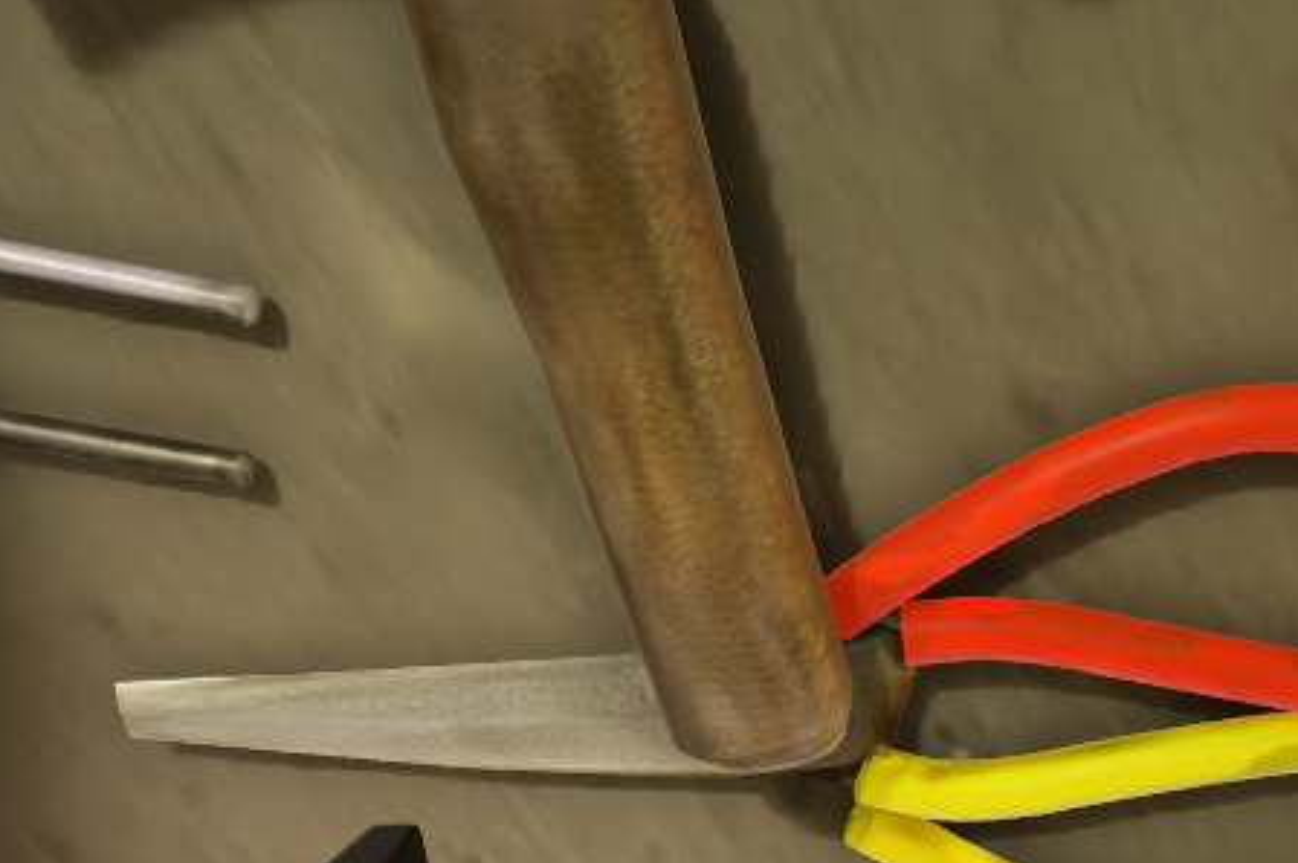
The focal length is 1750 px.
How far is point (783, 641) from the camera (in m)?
0.215
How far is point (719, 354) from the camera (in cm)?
19.8
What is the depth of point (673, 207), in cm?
18.8
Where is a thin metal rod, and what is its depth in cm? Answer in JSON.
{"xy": [201, 296], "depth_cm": 21.5}
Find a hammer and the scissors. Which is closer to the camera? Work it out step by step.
Hammer: at (592, 244), depth ≈ 18.8 cm
Scissors: at (560, 722), depth ≈ 24.9 cm
Compare the depths: 18.8 < 24.9
Closer to the camera: hammer
